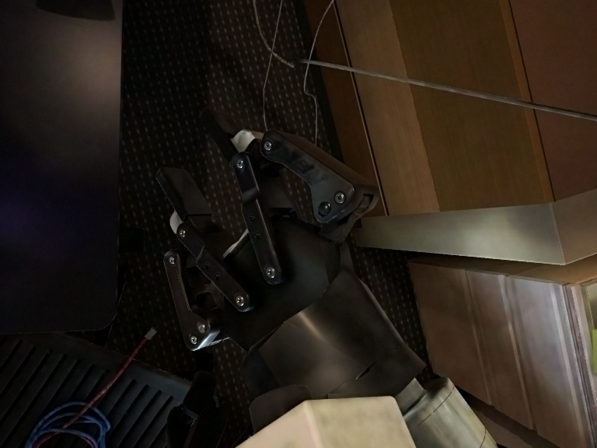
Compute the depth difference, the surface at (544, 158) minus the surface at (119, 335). -22.0 inches.
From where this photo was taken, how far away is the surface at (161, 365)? 46.9 inches.
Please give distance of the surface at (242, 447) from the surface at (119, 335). 47.0 inches.
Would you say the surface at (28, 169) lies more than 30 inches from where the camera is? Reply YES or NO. NO.
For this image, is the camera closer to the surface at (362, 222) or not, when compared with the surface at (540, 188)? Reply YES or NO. NO.
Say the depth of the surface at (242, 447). 4.1 inches.
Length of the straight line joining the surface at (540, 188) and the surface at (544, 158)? 1.7 inches.
